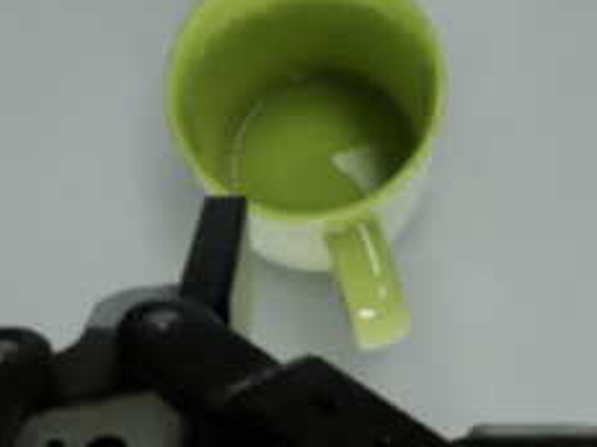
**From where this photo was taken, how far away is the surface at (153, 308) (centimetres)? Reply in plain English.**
Maybe 11.6 centimetres.

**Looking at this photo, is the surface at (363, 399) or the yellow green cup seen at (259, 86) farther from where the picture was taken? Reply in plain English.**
The yellow green cup seen at (259, 86) is further.

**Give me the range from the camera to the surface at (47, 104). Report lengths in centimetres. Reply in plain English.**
The camera is 38.8 centimetres from the surface at (47, 104).

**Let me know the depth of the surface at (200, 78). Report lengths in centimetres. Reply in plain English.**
31.3 centimetres, roughly.

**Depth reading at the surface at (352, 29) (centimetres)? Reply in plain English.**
It's about 33.1 centimetres away.

